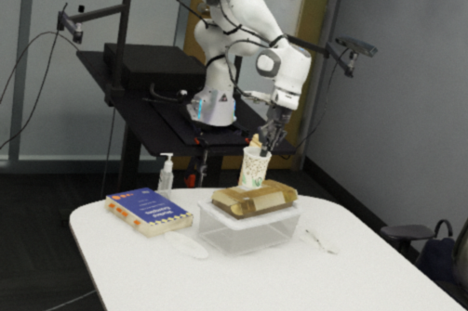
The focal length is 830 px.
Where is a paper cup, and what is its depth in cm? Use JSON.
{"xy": [257, 170], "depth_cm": 257.4}
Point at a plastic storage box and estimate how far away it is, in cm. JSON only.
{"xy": [207, 229], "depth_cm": 271.1}
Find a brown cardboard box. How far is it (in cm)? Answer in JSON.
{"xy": [235, 200], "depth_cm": 264.4}
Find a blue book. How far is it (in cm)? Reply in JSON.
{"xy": [154, 207], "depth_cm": 277.9}
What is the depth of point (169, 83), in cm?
361.3
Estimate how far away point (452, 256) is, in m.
3.268
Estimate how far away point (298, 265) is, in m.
2.708
